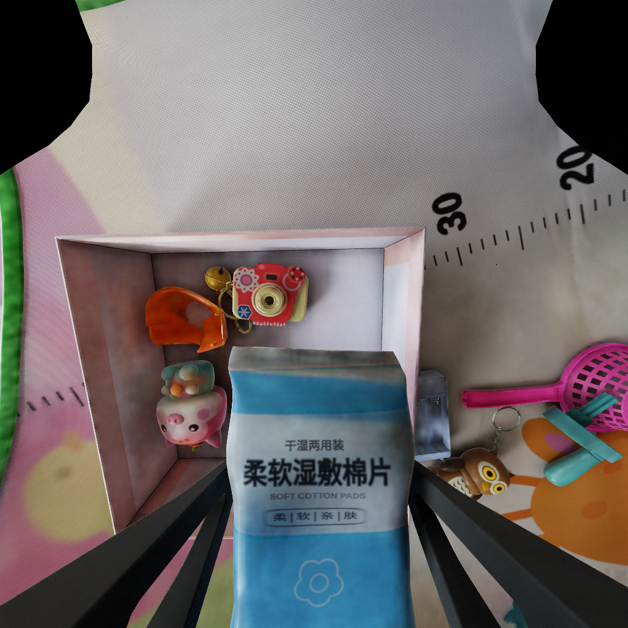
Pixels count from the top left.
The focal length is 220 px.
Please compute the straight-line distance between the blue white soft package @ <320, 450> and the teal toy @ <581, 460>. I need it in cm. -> 26.9 centimetres
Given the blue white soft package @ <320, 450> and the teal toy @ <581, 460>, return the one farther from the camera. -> The teal toy
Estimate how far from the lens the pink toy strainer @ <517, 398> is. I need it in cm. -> 19.6 centimetres
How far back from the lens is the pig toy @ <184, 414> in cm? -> 15.5 centimetres
